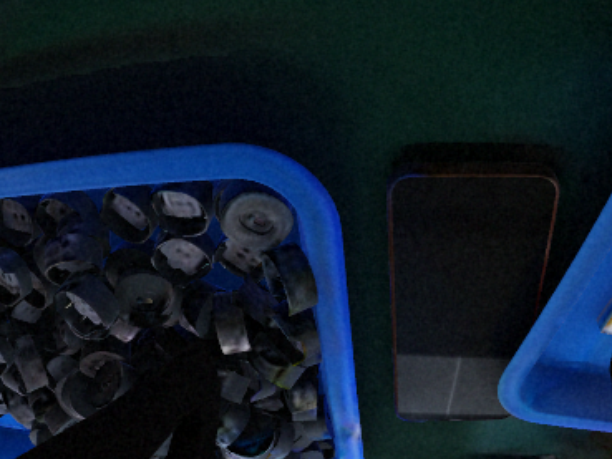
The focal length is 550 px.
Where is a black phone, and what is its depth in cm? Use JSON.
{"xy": [503, 216], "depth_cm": 21.8}
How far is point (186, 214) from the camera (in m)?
0.22
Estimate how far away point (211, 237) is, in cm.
23.8
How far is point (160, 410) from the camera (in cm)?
8.9
